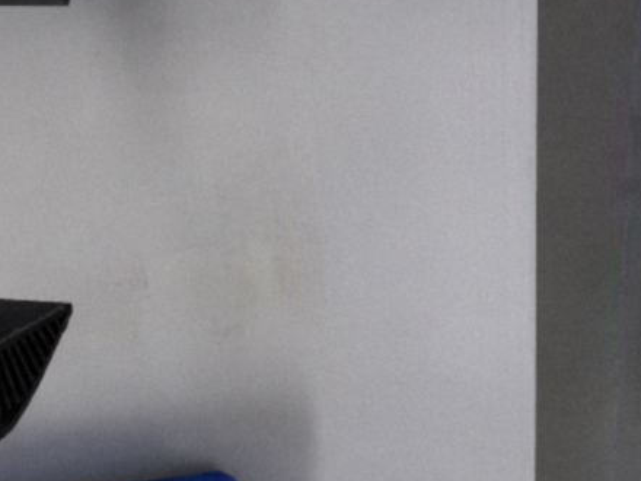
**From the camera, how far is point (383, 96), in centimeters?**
34.0 cm

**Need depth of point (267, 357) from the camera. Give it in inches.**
14.0 in

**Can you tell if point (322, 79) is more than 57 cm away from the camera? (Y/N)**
N

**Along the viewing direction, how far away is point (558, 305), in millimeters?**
1484 mm

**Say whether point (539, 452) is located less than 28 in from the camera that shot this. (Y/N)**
N

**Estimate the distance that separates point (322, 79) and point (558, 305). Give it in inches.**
52.1 in

